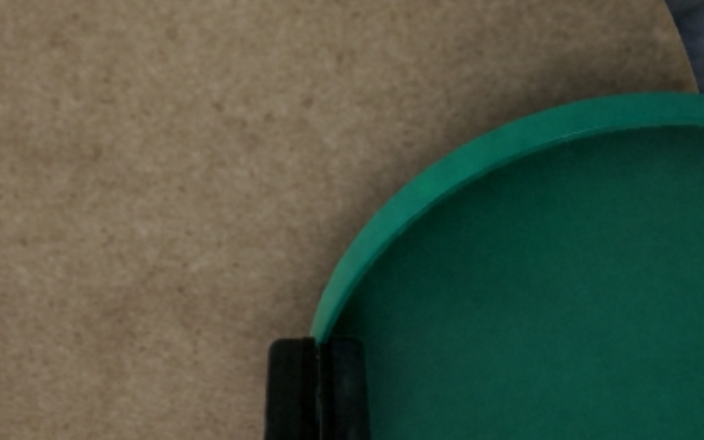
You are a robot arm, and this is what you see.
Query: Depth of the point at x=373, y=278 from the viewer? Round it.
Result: 6 in from the camera.
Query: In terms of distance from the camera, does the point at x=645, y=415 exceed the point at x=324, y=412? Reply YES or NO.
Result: YES
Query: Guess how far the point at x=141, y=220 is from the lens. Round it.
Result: The point at x=141, y=220 sits about 7 in away.
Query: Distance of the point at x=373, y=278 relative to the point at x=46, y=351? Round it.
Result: Looks like 2 in.
